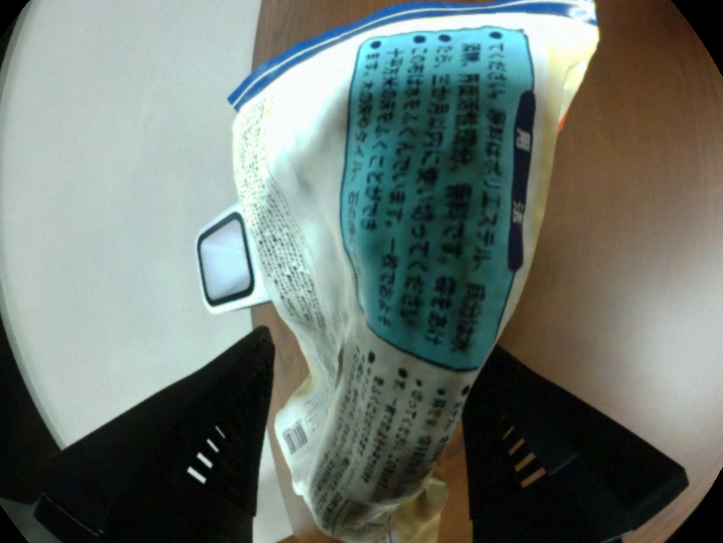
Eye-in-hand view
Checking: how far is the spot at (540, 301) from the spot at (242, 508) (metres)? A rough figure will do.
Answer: 0.15
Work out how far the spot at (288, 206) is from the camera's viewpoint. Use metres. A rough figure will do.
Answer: 0.07
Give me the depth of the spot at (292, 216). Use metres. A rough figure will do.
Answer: 0.08
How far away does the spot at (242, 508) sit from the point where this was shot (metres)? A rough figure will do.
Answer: 0.06
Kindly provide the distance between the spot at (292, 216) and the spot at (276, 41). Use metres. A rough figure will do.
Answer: 0.35
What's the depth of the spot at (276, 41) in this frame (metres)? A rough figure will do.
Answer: 0.27
